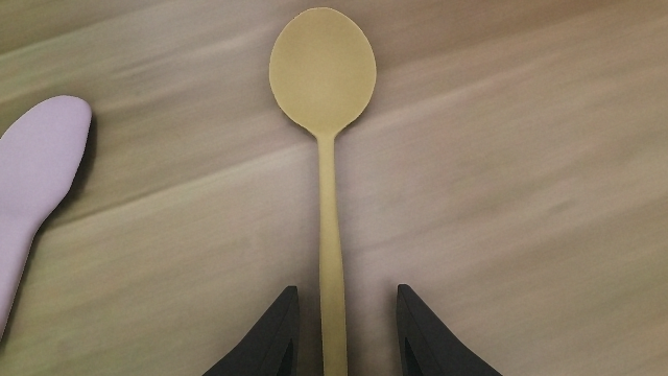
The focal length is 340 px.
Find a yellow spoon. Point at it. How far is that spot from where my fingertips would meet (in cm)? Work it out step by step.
Where the fingertips would meet: pixel (347, 300), depth ≈ 10.6 cm
Yellow spoon: pixel (318, 91), depth ≈ 13.6 cm
Forward = object depth − fingertip depth = 13.6 − 10.6 = 3.0 cm
Right of the fingertips ≈ -1.0 cm
Down from the fingertips ≈ -7.4 cm
Total distance = √(forward² + right² + down²) = √(3.0² + (-1.0)² + (-7.4)²) = 8.0 cm
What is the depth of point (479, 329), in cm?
12.3
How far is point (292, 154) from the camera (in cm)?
13.4
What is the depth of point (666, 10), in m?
0.145
